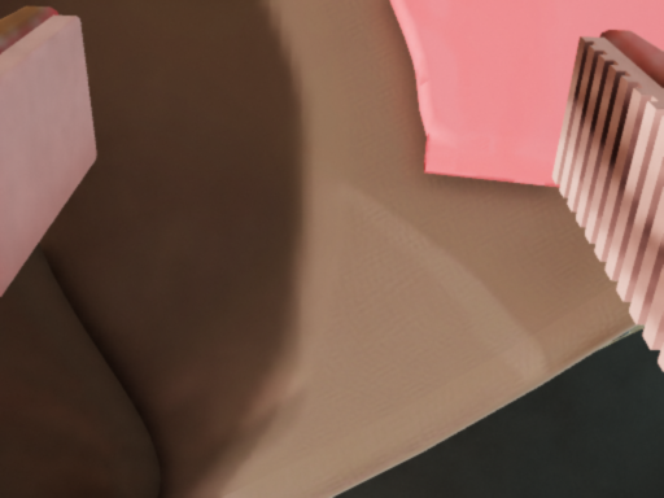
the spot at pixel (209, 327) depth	25.9 centimeters
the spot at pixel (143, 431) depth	25.0 centimeters
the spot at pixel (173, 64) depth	26.7 centimeters
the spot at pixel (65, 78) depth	9.1 centimeters
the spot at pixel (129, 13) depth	26.8 centimeters
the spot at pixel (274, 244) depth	26.2 centimeters
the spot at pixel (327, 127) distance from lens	26.6 centimeters
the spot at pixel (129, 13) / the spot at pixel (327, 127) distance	8.0 centimeters
